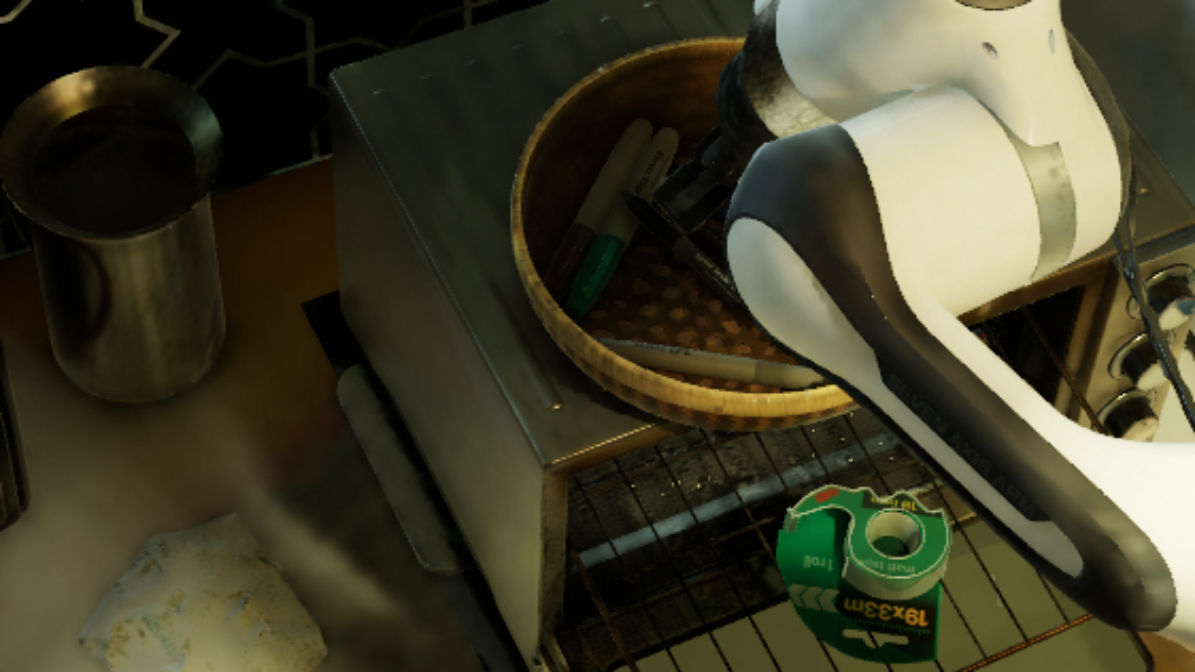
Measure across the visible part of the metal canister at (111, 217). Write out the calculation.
Real size: about 21.4 cm
Edge pixels: (110, 66), (114, 401)
Size in pixels = sqrt((114 - 110)^2 + (401 - 66)^2) = 335 px
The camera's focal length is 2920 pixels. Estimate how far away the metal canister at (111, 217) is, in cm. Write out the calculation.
Distance = focal length * real size / size in pixels = 2920 * 21.4 / 335 = 186.5 cm
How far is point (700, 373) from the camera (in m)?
1.54
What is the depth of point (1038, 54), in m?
1.23
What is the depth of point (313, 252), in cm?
191.0
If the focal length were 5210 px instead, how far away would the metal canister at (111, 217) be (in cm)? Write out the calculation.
Distance = focal length * real size / size in pixels = 5210 * 21.4 / 335 = 332.8 cm
